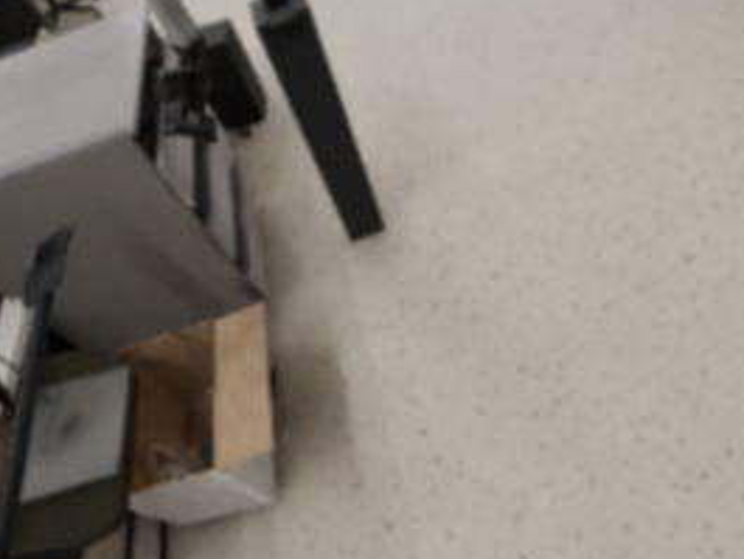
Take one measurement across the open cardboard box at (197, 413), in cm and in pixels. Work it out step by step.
Real span: about 52.8 cm
Opposite edges: (192, 326), (204, 519)
Span in the image = sqrt((204 - 192)^2 + (519 - 326)^2) = 193 px
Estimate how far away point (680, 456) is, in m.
1.282
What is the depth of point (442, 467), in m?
1.413
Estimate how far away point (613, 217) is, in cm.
170.7
